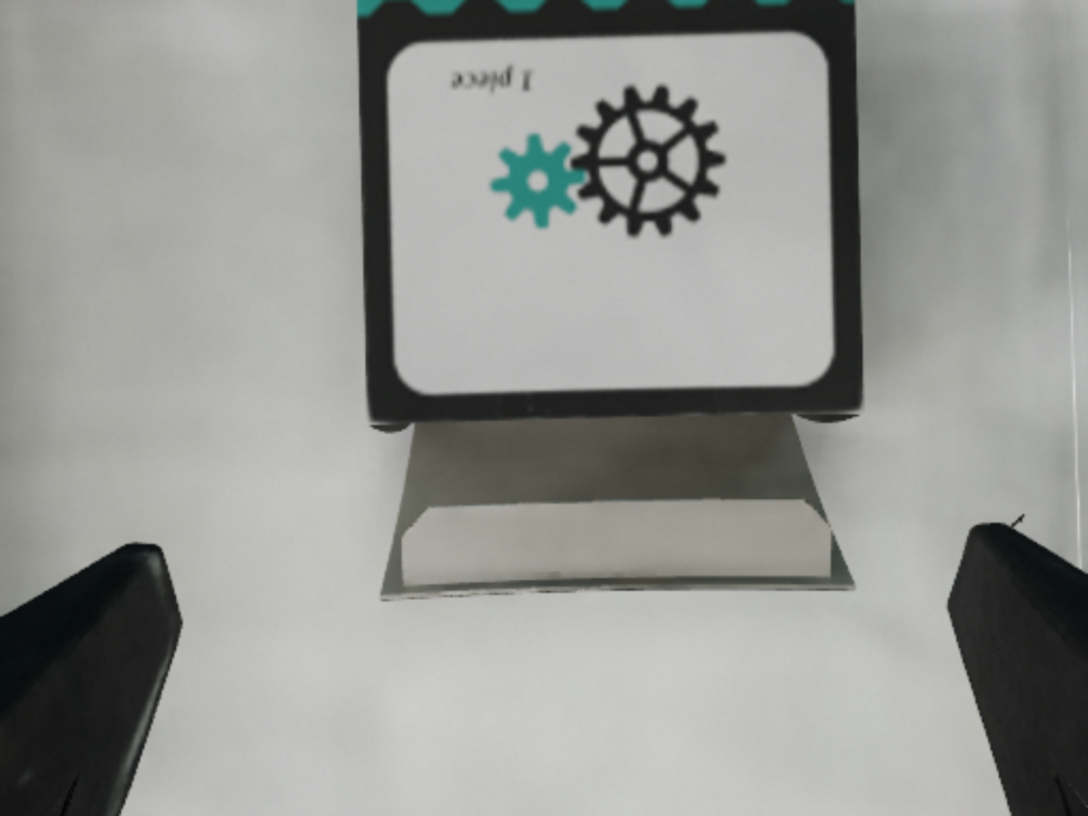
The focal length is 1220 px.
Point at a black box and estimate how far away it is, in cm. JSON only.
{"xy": [540, 205], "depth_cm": 14.2}
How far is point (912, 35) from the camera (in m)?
0.19
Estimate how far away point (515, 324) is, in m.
0.14
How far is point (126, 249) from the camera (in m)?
0.19
